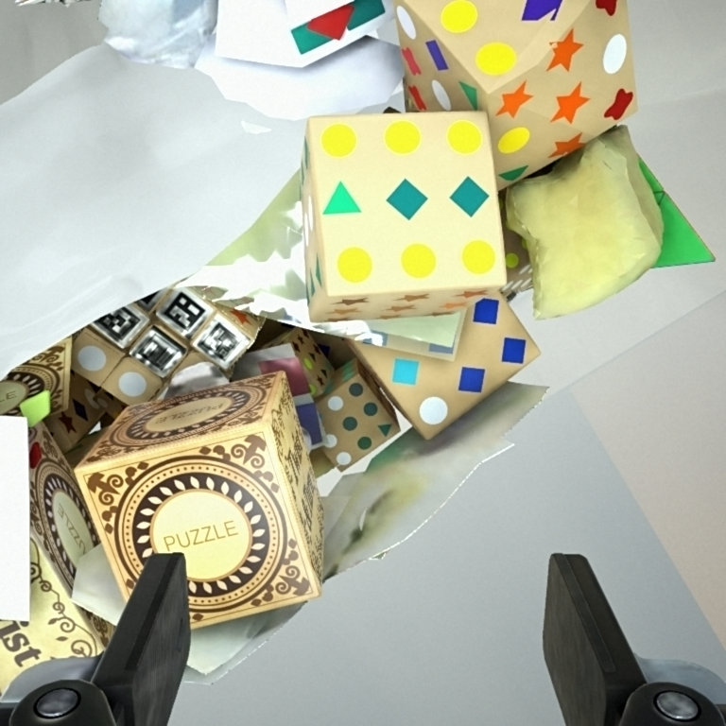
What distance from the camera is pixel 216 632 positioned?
26.1cm

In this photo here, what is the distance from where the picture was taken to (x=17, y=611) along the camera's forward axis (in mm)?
244

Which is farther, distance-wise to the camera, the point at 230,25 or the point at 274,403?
the point at 230,25

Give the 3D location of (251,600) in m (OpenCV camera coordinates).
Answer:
(-0.033, 0.072, 0.249)

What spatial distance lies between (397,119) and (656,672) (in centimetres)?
18.0

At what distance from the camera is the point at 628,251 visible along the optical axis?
0.274 m

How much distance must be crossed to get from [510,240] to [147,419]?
15.3 centimetres

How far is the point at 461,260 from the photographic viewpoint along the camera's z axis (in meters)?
0.249

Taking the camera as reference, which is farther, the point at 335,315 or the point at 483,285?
the point at 335,315

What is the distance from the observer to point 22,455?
0.791 feet

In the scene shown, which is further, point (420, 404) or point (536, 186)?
point (420, 404)

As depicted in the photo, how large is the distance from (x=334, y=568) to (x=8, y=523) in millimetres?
101

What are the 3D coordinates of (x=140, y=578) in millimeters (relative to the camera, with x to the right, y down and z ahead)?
(-37, 36, 139)

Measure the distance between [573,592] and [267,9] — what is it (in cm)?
23.0

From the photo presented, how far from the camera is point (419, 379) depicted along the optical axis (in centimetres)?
31.8

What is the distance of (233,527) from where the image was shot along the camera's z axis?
0.793 ft

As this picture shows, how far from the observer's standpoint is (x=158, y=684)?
129 millimetres

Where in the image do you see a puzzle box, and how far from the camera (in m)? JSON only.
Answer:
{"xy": [246, 474], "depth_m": 0.237}
